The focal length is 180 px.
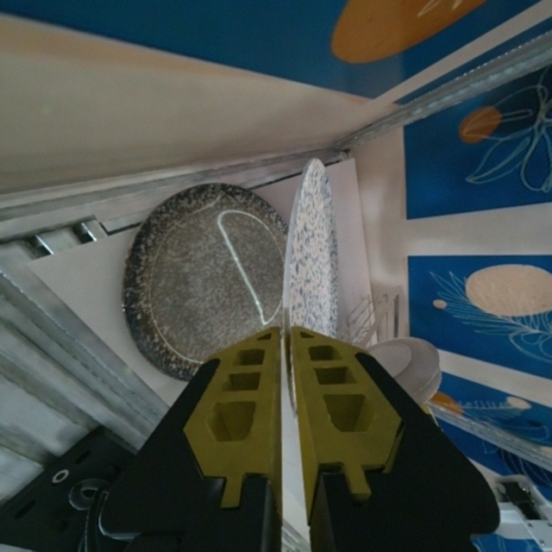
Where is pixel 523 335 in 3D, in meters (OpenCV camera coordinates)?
(0.736, 0.178, 0.523)

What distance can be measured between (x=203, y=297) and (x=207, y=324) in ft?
0.127

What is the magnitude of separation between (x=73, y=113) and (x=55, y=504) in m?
0.300

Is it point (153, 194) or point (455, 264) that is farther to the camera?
point (455, 264)

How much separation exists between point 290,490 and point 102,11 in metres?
0.721

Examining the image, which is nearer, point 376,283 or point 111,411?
point 111,411

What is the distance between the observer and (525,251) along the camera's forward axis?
438mm

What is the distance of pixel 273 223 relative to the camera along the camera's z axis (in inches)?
12.06

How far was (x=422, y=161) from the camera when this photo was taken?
1.545 ft

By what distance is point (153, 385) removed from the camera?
208 mm

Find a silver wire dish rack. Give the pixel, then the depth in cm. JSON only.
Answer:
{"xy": [396, 308], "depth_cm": 62.2}

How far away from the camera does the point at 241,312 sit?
0.910 feet

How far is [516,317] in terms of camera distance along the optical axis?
1.684ft

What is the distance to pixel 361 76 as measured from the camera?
0.647 ft

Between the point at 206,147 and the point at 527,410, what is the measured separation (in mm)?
1226

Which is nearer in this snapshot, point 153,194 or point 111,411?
point 111,411

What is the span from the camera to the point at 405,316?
73.0cm

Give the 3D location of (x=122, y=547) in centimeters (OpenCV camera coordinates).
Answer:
(-12.6, 22.3, 14.5)
